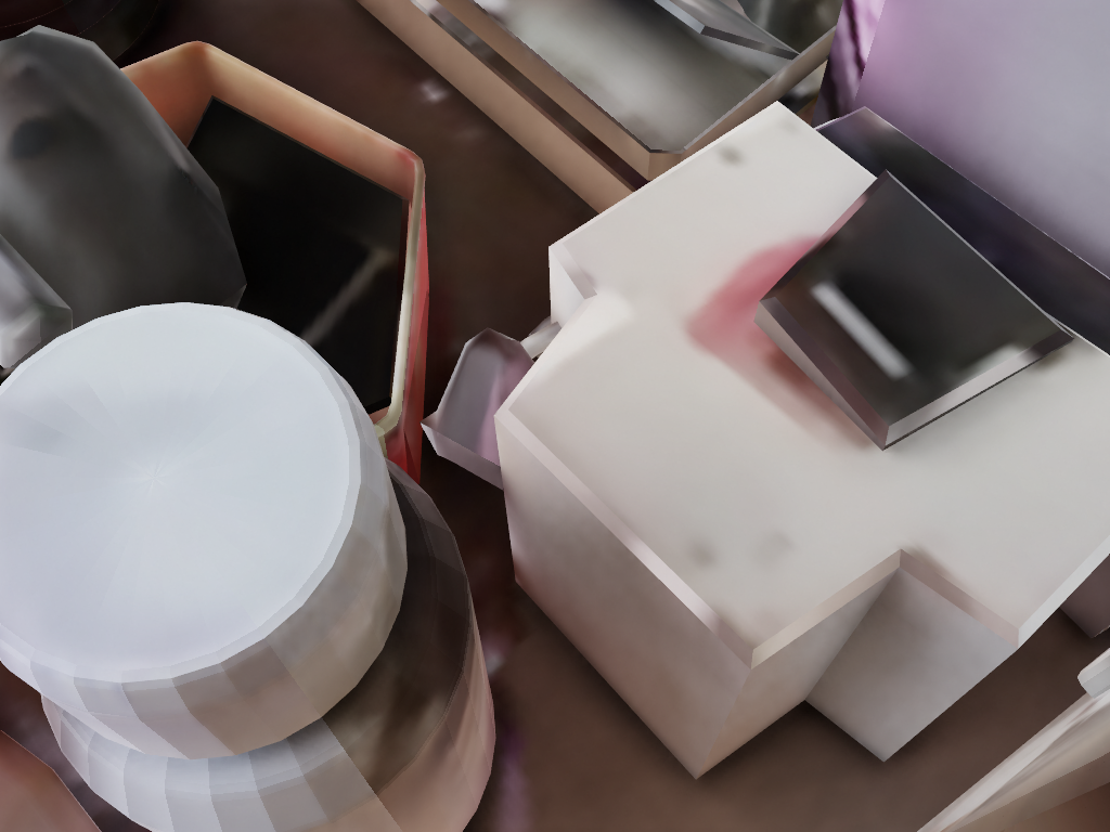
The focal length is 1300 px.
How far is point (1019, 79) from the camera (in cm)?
19.9
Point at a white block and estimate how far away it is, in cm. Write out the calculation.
Location: (809, 384)
Edges: (588, 222), (995, 669)
Size in pixels = sqrt((995 - 588)**2 + (669 - 222)**2) = 605 px
Physical size ~ 7.8 cm
Depth = focal length * physical size / size in pixels = 1300 * 7.8 / 605 = 16.8 cm
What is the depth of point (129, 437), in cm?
11.8
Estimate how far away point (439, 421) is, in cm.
19.5
